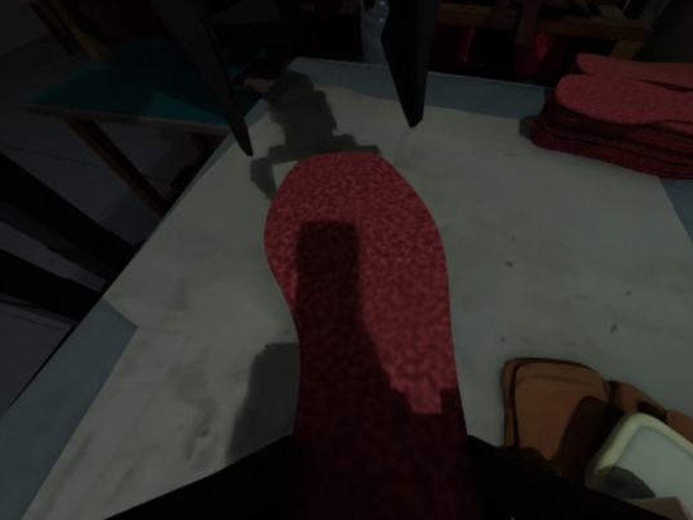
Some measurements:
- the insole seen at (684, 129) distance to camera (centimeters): 24.3
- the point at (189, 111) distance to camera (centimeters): 66.7
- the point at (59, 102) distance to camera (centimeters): 70.5
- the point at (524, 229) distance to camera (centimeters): 25.9
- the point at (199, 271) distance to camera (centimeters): 25.7
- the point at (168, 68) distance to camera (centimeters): 78.9
